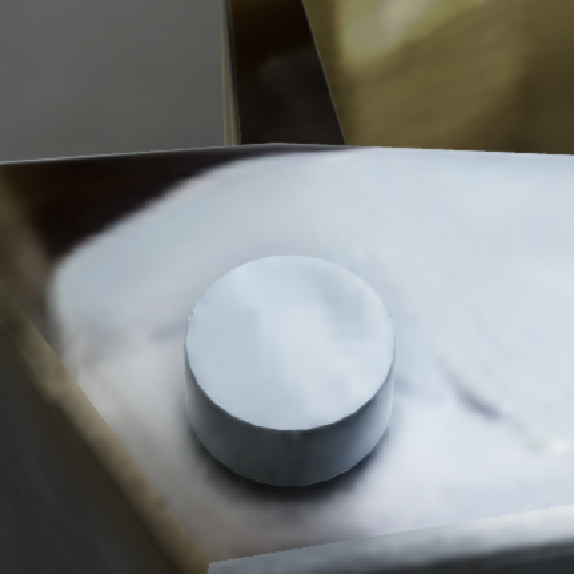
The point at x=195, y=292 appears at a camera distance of 403 mm.
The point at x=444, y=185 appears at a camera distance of 418 mm.
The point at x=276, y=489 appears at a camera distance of 379 mm.
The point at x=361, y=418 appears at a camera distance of 366 mm.
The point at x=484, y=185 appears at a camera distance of 418 mm.
